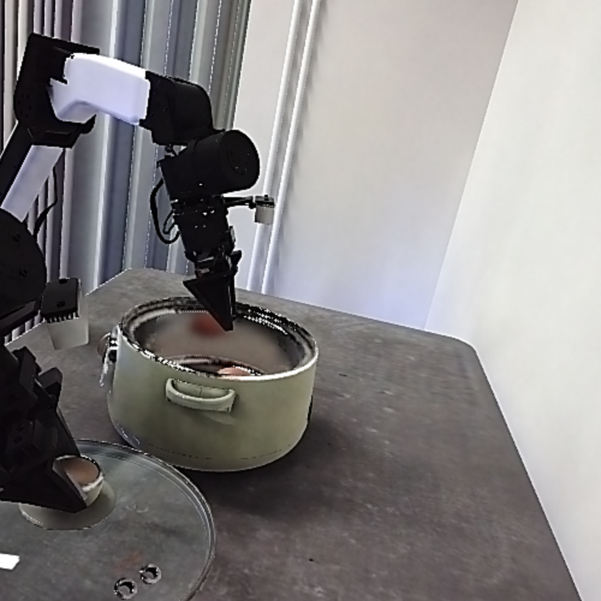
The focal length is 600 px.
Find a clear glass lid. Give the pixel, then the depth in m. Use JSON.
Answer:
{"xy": [64, 565], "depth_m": 0.411}

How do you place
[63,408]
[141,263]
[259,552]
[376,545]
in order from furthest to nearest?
[141,263] → [63,408] → [376,545] → [259,552]

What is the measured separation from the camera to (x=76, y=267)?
7.101 feet

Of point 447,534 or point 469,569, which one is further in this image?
point 447,534

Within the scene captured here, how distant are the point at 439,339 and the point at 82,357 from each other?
732mm

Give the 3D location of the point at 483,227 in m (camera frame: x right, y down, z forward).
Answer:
(0.455, -0.179, 1.467)

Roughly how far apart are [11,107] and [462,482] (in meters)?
1.87

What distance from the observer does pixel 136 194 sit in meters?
2.03

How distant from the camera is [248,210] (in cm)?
197.0

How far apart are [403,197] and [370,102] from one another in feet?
0.99

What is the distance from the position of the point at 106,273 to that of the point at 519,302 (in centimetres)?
151.9

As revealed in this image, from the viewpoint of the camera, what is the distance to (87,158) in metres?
2.06

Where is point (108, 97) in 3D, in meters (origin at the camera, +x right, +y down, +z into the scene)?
(-0.225, -0.238, 0.735)

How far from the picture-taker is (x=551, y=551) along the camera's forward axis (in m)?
0.65

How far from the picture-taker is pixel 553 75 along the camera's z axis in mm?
1171

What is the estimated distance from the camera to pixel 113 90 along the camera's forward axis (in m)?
0.73

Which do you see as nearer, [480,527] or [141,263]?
[480,527]

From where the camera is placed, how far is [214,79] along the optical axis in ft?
6.20
